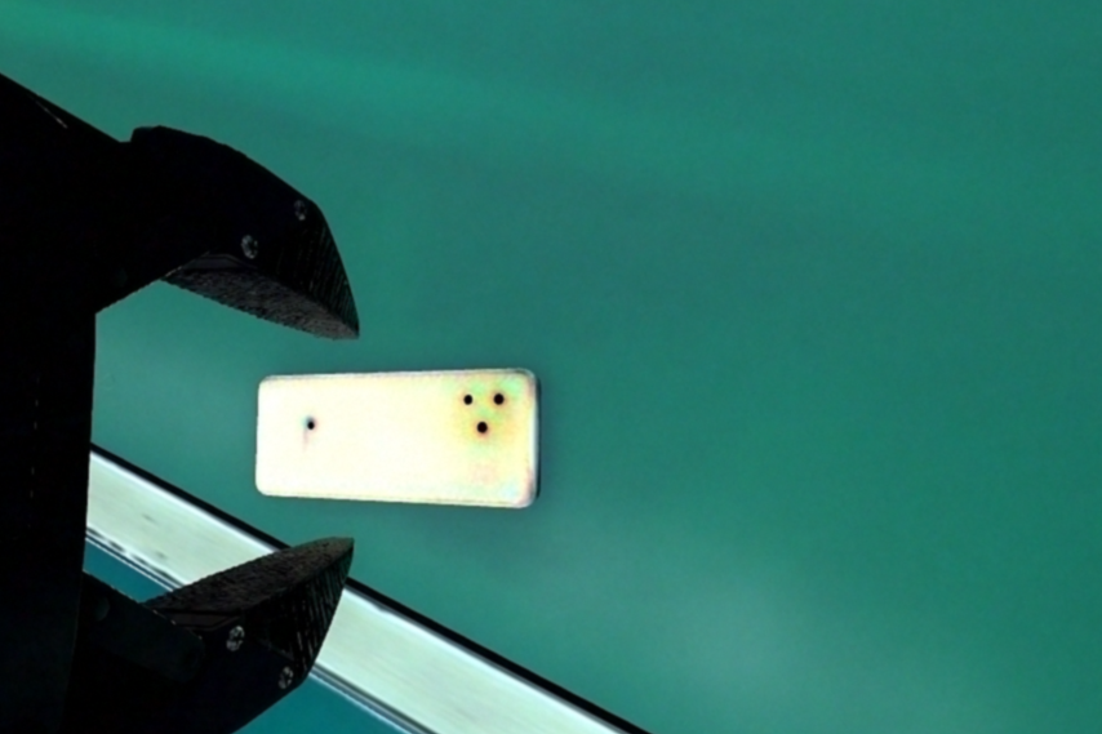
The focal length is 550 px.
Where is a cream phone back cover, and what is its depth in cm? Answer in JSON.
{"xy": [421, 428], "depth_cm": 20.6}
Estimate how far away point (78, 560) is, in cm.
6.8
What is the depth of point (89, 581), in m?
0.08
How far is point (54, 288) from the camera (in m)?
0.07
